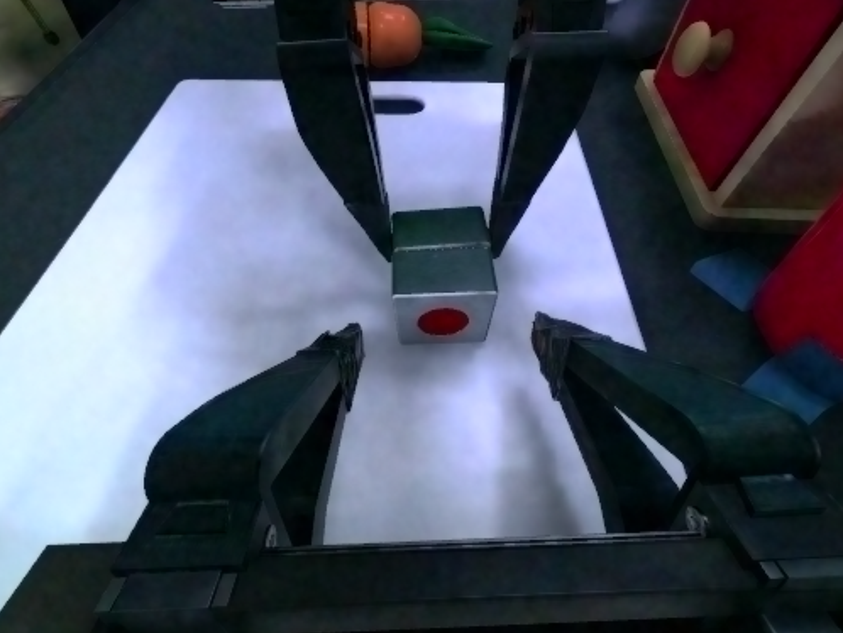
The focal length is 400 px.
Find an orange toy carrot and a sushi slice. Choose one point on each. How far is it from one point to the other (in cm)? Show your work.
Orange toy carrot: at (396, 31), depth ≈ 28.0 cm
Sushi slice: at (446, 290), depth ≈ 13.7 cm
Offset in the image plane ≈ 19.1 cm
Depth offset = 28.0 - 13.7 = 14.3 cm
Total distance = √(offset in the image plane² + depth offset²) = √(19.1² + 14.3²) = 23.9 cm
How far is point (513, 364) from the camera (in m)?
0.16
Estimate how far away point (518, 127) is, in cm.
12.7
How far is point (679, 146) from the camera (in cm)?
23.4
